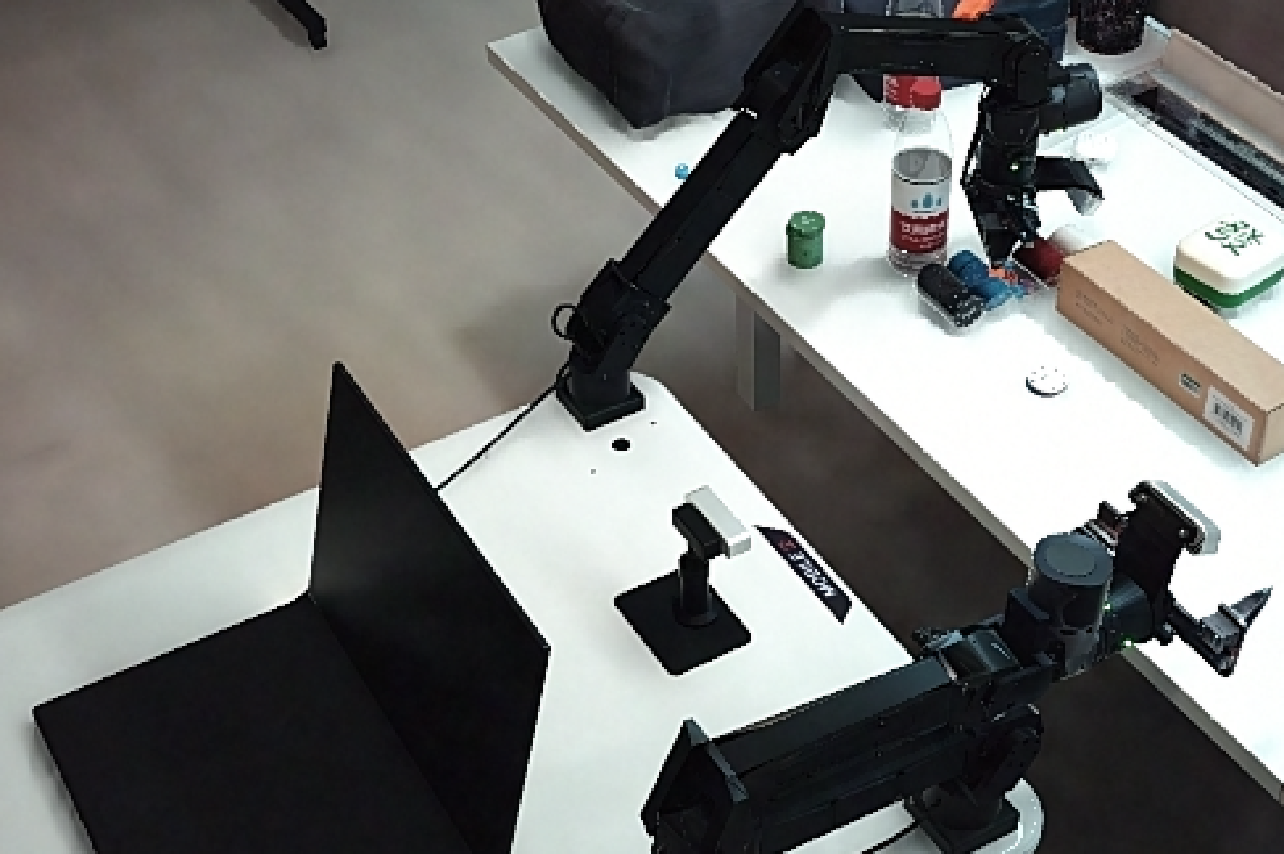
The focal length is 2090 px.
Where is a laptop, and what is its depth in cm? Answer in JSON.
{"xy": [391, 744], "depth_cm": 172.9}
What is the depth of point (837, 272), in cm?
223.9
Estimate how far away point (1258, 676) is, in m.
1.788
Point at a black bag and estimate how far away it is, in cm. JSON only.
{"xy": [686, 6], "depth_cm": 237.9}
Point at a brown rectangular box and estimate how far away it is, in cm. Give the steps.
Location: (1258, 423)
Opposite edges: (1155, 387), (1212, 313)
Apparent size = sqrt((1212 - 1155)^2 + (387 - 313)^2) = 93 px
True size: about 9.1 cm
Depth = focal length * true size / apparent size = 2090 * 9.1 / 93 = 204.5 cm
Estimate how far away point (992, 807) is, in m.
1.641
